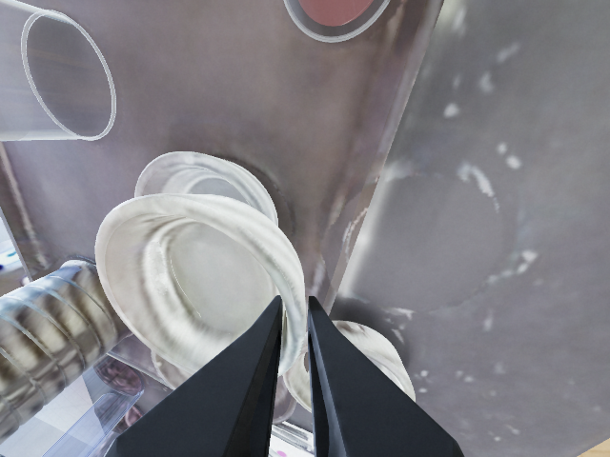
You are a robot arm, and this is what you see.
Input: How much distance separates the camera from point <322, 304> in m?
Output: roughly 0.178 metres
Input: Give me the range from the camera to point <377, 36>. [m]
Output: roughly 0.116 metres
Input: From the camera, how far is point <213, 0> in m?
Output: roughly 0.128 metres
